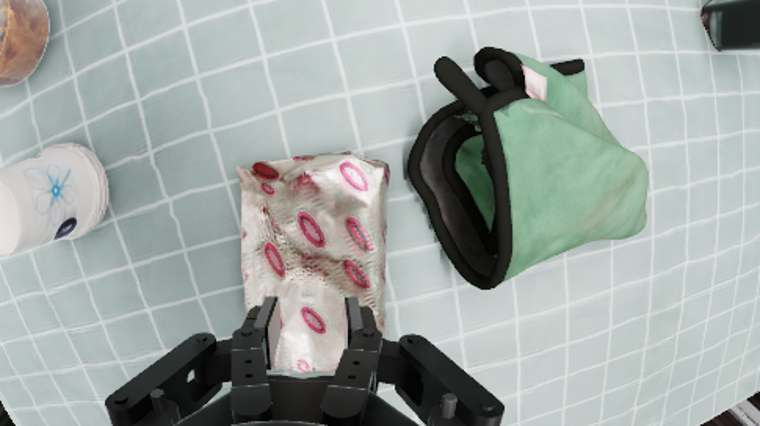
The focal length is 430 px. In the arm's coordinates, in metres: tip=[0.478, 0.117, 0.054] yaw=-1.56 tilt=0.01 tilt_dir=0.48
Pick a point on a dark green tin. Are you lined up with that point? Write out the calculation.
Dark green tin: pixel (751, 25)
Spot straight below the gripper: (316, 269)
Gap right in the image ~ 0.343 m
Gap up in the image ~ 0.212 m
Image right, in the arm's axes = (cos(yaw), sin(yaw)) = (cos(-1.56), sin(-1.56)) = (0.011, -1.000)
Image up, in the arm's axes = (-sin(yaw), cos(yaw)) = (1.000, 0.011)
Move = gap right * image right + gap up * image up = 0.343 * (0.011, -1.000) + 0.212 * (1.000, 0.011) = (0.216, -0.341) m
Target = tip + move = (0.478, 0.117) + (0.216, -0.341) = (0.694, -0.224) m
Distance to move = sqrt(0.216**2 + (-0.341)**2) = 0.404 m
Lined up (within 0.02 m)? 0.404 >= 0.02, so no
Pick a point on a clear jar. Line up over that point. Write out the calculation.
Clear jar: pixel (11, 66)
Spot straight below the gripper: (316, 269)
Gap right in the image ~ -0.221 m
Gap up in the image ~ 0.157 m
Image right, in the arm's axes = (cos(yaw), sin(yaw)) = (cos(-1.56), sin(-1.56)) = (0.011, -1.000)
Image up, in the arm's axes = (-sin(yaw), cos(yaw)) = (1.000, 0.011)
Move = gap right * image right + gap up * image up = -0.221 * (0.011, -1.000) + 0.157 * (1.000, 0.011) = (0.155, 0.223) m
Target = tip + move = (0.478, 0.117) + (0.155, 0.223) = (0.633, 0.340) m
Distance to move = sqrt(0.155**2 + 0.223**2) = 0.272 m
Lined up before moving (within 0.02 m)? 0.272 >= 0.02, so no
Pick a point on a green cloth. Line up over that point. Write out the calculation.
Green cloth: pixel (528, 190)
Spot straight below the gripper: (316, 269)
Gap right in the image ~ 0.118 m
Gap up in the image ~ 0.063 m
Image right, in the arm's axes = (cos(yaw), sin(yaw)) = (cos(-1.56), sin(-1.56)) = (0.011, -1.000)
Image up, in the arm's axes = (-sin(yaw), cos(yaw)) = (1.000, 0.011)
Move = gap right * image right + gap up * image up = 0.118 * (0.011, -1.000) + 0.063 * (1.000, 0.011) = (0.064, -0.117) m
Target = tip + move = (0.478, 0.117) + (0.064, -0.117) = (0.542, 0.000) m
Distance to move = sqrt(0.064**2 + (-0.117)**2) = 0.133 m
Lined up before moving (within 0.02 m)? 0.133 >= 0.02, so no
